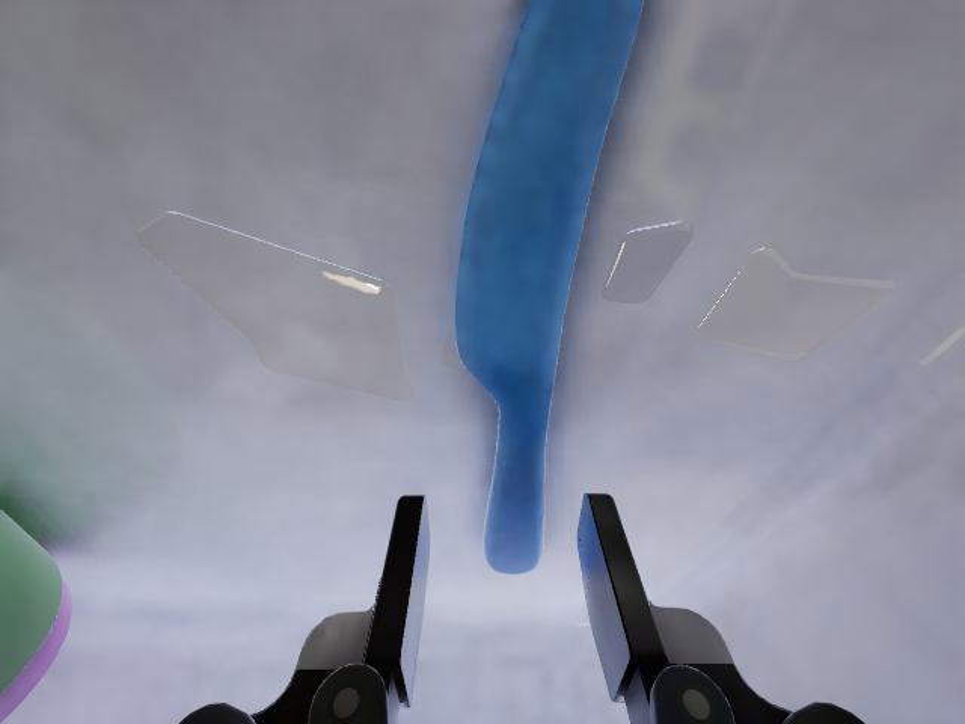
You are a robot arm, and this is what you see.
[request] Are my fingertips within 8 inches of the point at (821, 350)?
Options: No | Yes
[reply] Yes
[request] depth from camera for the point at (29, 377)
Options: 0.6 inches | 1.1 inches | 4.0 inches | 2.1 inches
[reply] 4.0 inches
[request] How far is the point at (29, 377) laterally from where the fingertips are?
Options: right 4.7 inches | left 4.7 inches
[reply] left 4.7 inches
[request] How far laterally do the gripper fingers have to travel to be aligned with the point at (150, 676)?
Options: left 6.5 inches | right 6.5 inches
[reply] left 6.5 inches
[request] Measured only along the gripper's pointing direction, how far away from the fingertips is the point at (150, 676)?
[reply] 0.6 inches
